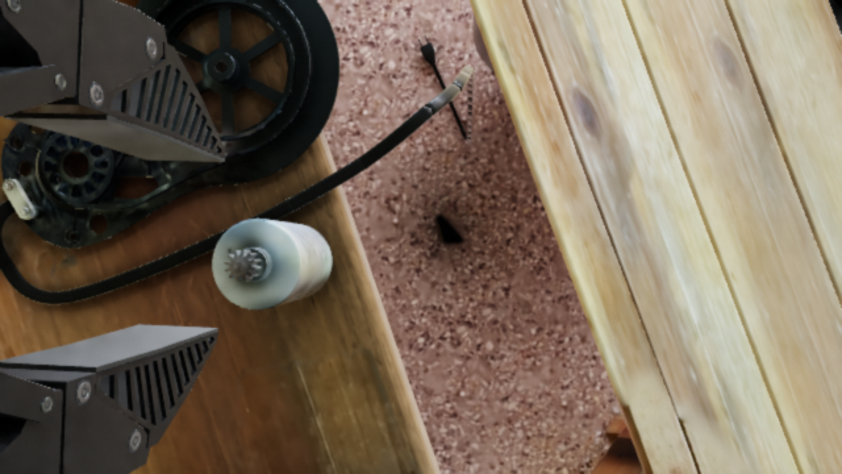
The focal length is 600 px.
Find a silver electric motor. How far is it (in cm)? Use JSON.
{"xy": [270, 249], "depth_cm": 23.2}
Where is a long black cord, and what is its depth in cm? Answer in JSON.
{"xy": [341, 174], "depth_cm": 29.0}
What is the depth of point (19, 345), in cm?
30.4
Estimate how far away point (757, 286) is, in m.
0.605
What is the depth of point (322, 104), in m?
0.293
